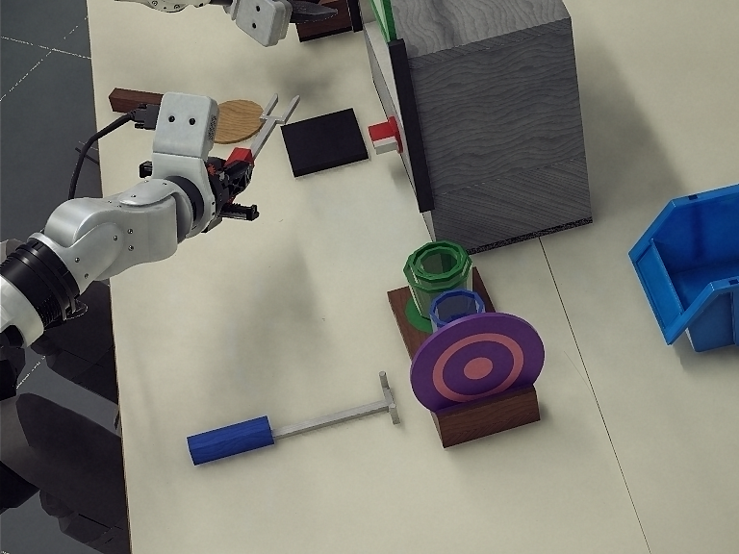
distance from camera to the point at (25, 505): 2.6 m
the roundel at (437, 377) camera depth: 1.5 m
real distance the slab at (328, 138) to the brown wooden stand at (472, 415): 0.4 m
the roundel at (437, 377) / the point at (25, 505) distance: 1.2 m
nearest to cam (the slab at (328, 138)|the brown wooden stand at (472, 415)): The brown wooden stand
